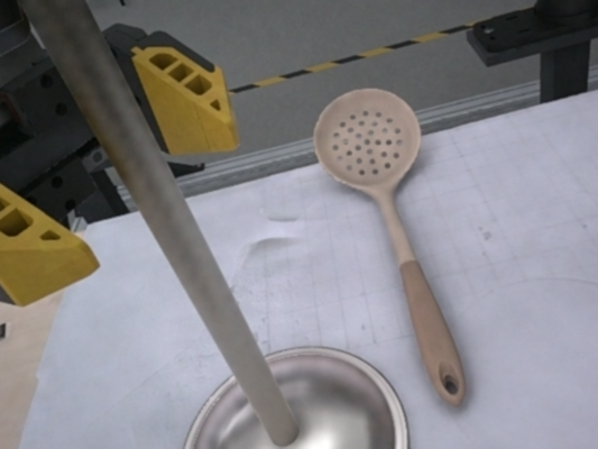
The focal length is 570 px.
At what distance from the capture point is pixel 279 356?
419 mm

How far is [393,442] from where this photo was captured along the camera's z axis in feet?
1.13

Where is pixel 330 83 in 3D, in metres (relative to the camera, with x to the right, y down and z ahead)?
(0.117, -0.523, 2.131)

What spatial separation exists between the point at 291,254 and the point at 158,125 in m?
0.23

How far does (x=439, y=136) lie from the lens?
0.57 meters

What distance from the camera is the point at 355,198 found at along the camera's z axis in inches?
21.13

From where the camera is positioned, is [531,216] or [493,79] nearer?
[531,216]

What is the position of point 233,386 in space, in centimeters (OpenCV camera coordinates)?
(-4.6, 11.5, 40.7)

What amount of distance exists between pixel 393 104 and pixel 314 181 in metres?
0.11

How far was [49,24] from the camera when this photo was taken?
0.18 m

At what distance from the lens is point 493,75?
1.87 metres

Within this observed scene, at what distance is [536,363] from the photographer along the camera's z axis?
0.36m

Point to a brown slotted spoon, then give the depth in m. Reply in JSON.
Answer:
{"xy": [440, 370], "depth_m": 0.361}

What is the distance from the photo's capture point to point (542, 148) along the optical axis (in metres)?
0.52

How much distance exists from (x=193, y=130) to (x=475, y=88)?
1.73 metres

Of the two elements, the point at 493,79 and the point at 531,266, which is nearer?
the point at 531,266

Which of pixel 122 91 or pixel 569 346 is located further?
pixel 569 346

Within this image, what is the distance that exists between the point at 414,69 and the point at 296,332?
178.3 cm

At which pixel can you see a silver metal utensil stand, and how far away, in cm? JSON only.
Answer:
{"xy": [301, 415], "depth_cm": 36.2}
